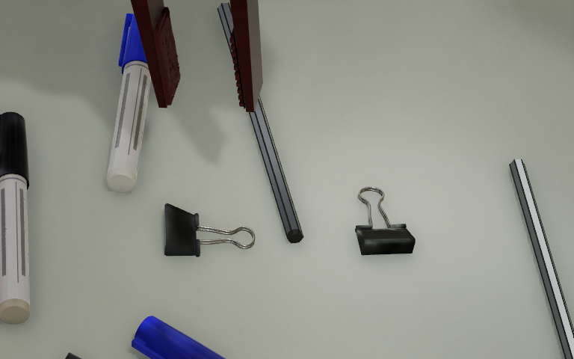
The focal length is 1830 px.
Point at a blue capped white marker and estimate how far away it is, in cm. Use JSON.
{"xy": [131, 91], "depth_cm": 94.8}
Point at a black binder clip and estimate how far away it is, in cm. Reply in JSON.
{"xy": [187, 242], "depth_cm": 89.4}
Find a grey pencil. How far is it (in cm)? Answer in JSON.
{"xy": [293, 226], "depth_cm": 90.8}
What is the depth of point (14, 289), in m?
0.845
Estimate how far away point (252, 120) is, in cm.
96.2
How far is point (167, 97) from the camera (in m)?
0.860
